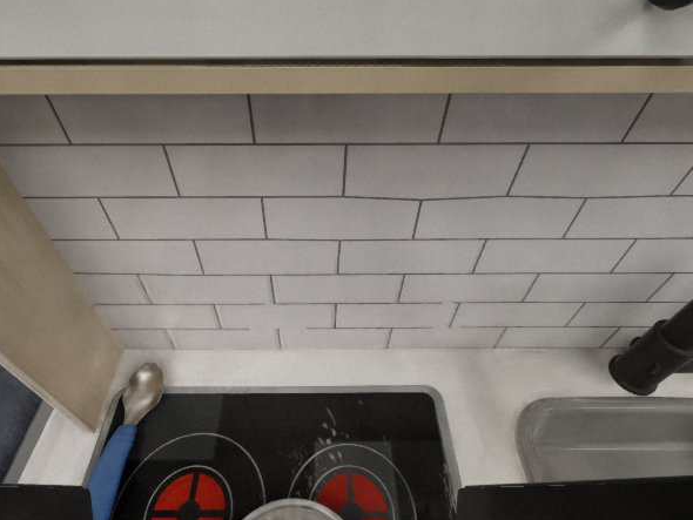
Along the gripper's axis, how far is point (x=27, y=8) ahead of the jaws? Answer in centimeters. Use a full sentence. Along the gripper's pointing direction, point (x=27, y=8) lies ahead of the fingertips by 5.1 cm.
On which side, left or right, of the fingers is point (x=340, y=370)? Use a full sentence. Measured against the claw, point (x=340, y=370) lies right.
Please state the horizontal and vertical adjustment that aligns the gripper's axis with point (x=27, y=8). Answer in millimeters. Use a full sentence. The sideways and vertical offset from the gripper's axis to point (x=27, y=8) is 73 mm left and 112 mm up.
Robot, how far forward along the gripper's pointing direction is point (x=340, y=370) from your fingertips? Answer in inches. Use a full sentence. Ignoring sideways offset, point (x=340, y=370) is ahead of the fingertips along the tool axis by 10.5 in.
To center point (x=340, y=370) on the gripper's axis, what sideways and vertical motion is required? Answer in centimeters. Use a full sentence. To center point (x=340, y=370) on the tool axis, the gripper moves 2.9 cm right and 11.2 cm down.
